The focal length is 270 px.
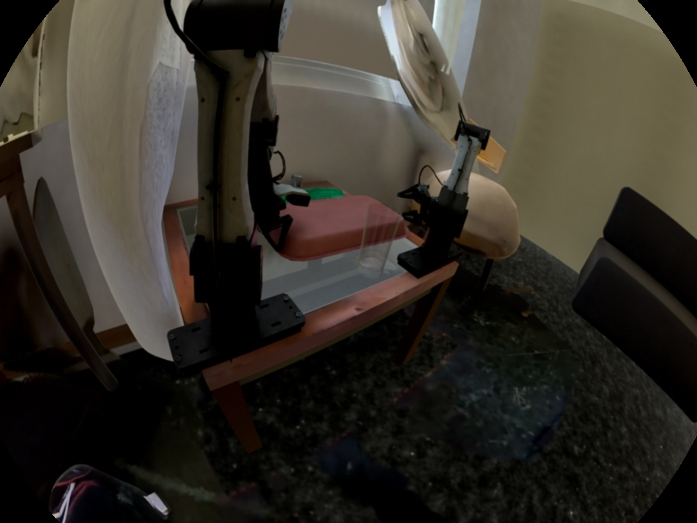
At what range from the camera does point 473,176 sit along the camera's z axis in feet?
3.60

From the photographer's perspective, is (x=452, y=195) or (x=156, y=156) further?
(x=452, y=195)

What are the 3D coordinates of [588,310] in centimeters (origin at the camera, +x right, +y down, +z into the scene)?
(142.4, 29.2, 112.6)

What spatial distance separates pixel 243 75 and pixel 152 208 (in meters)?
0.36

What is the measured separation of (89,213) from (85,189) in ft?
0.17

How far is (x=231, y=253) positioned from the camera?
268mm

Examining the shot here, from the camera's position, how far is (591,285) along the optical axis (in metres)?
1.09

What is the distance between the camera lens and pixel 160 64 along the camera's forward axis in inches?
11.91

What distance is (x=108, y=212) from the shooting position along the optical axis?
1.164 ft

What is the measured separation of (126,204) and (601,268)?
194.1cm

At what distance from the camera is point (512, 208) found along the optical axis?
102.0 centimetres

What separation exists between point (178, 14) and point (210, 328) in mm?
584

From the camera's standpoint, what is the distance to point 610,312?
100.6 cm

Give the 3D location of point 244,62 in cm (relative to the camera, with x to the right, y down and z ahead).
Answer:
(-9.1, -17.3, 17.6)

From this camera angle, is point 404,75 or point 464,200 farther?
point 404,75

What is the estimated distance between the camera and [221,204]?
0.24 metres

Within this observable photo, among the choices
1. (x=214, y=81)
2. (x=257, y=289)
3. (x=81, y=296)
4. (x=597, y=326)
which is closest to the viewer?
(x=214, y=81)
